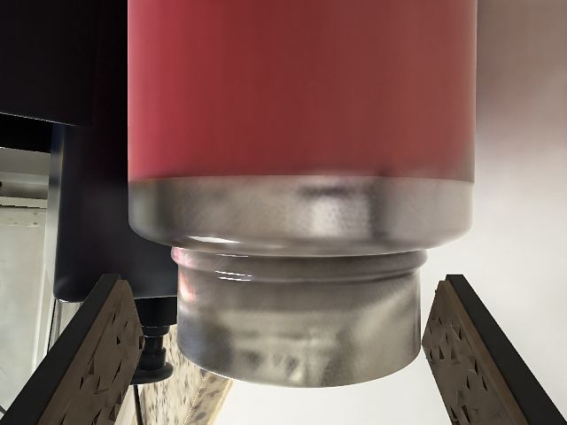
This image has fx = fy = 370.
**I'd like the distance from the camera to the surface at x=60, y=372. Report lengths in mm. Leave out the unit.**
70

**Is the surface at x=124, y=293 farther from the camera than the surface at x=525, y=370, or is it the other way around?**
surface at x=124, y=293

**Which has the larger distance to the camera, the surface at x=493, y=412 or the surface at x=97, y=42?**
surface at x=97, y=42

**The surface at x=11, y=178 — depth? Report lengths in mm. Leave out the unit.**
309

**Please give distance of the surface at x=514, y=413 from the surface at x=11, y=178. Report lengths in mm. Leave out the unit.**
367

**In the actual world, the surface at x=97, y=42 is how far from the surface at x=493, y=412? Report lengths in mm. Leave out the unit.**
139

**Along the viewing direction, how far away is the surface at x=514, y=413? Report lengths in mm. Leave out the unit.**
64

